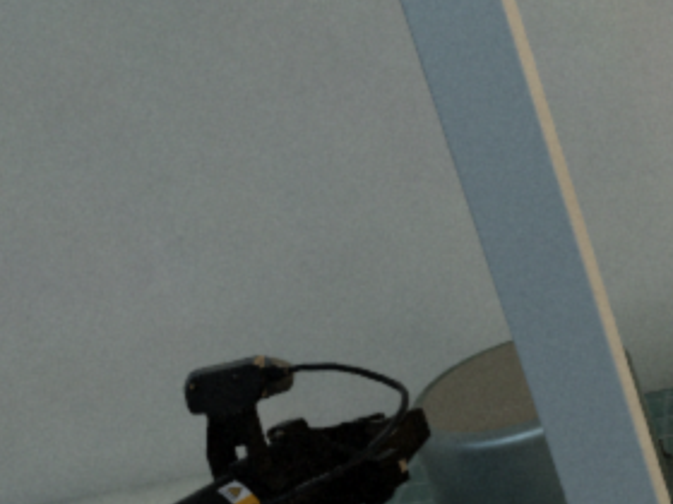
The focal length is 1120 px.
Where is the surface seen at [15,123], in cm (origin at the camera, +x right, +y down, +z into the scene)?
(-37.2, -15.1, 134.0)

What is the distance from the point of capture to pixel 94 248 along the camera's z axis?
136.7cm

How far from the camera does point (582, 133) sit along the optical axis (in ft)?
3.693

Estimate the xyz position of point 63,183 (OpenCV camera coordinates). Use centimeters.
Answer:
(-31.8, -8.2, 134.8)

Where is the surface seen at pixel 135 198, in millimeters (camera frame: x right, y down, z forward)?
(-231, -64, 1324)

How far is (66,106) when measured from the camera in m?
1.310

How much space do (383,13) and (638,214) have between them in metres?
0.338

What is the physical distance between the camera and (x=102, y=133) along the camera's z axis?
4.289 feet

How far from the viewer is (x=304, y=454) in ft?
2.263

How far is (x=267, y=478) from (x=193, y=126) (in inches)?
26.31

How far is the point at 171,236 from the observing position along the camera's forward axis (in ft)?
4.355

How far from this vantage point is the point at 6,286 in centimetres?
142.9

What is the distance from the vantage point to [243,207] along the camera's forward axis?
1283mm

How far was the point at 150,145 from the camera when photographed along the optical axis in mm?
1293
